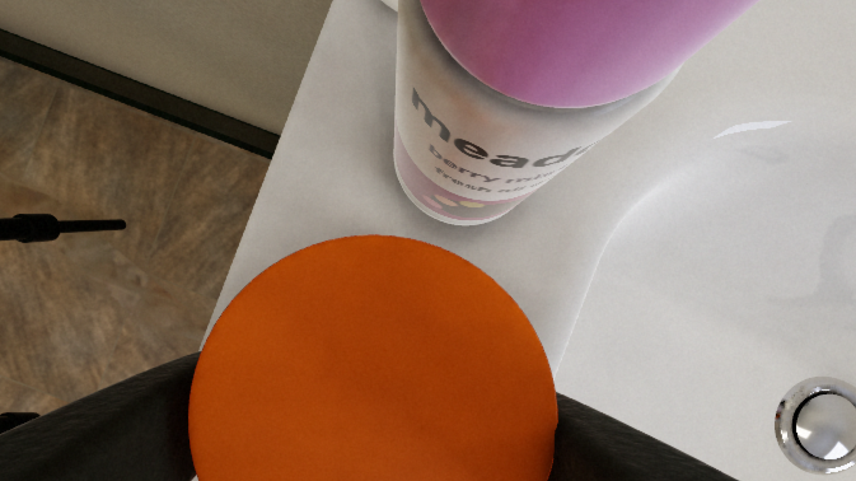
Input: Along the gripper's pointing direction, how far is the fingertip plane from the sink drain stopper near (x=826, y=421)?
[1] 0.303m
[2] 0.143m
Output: [2] 0.143m
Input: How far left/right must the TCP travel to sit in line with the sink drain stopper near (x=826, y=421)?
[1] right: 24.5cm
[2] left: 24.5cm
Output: [1] right: 24.5cm
